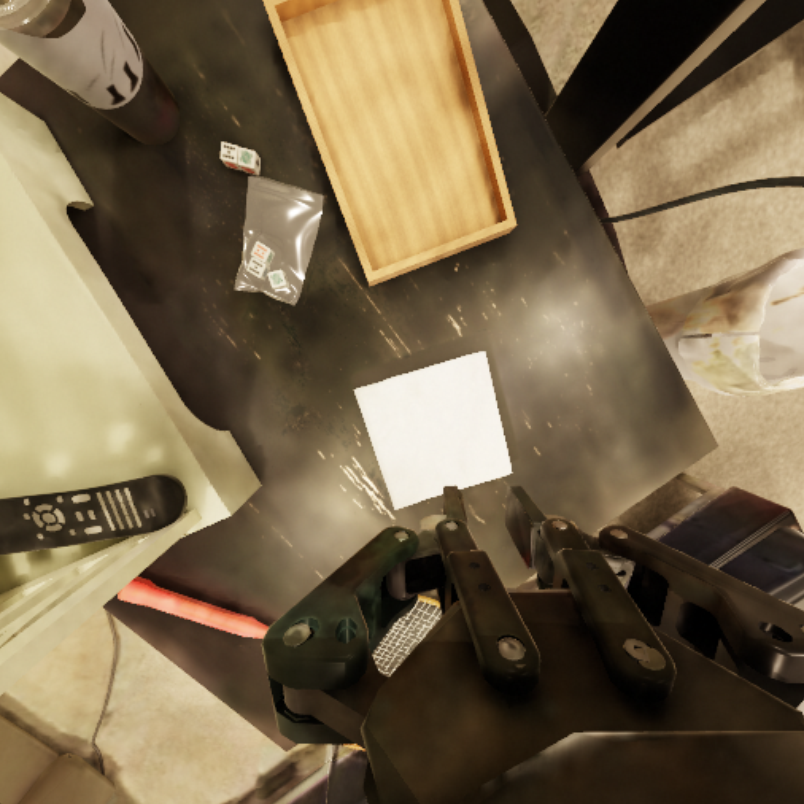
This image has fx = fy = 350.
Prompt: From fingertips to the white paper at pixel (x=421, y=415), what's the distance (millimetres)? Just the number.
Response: 270

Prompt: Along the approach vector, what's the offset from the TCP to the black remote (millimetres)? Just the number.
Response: 129

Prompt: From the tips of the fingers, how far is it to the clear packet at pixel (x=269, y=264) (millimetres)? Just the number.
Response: 348

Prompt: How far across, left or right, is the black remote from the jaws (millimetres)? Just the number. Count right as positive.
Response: -358

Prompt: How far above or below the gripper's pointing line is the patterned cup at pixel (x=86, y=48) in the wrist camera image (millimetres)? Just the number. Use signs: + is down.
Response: -274

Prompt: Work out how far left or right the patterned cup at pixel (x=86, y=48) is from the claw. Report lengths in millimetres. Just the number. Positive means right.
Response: -260

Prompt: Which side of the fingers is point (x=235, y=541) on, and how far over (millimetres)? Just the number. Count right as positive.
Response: -269

